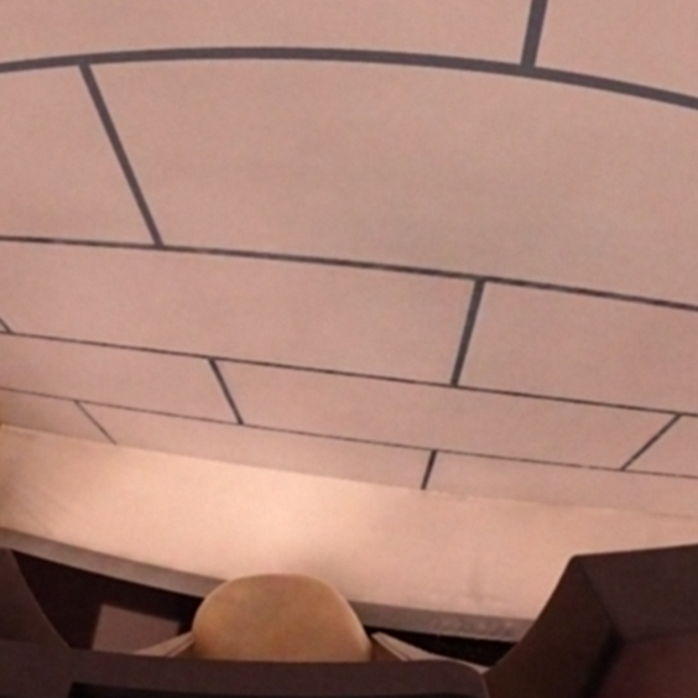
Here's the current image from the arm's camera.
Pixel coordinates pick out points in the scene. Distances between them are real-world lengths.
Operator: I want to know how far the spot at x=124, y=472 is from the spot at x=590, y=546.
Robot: Between the spot at x=124, y=472 and the spot at x=590, y=546, the distance is 14.7 cm.
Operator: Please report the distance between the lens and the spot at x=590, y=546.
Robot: The camera sees the spot at x=590, y=546 at a depth of 18.1 cm.
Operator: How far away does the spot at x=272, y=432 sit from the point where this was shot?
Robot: The estimated depth of the spot at x=272, y=432 from the camera is 16.6 cm.
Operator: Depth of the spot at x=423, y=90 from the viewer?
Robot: The estimated depth of the spot at x=423, y=90 from the camera is 6.6 cm.
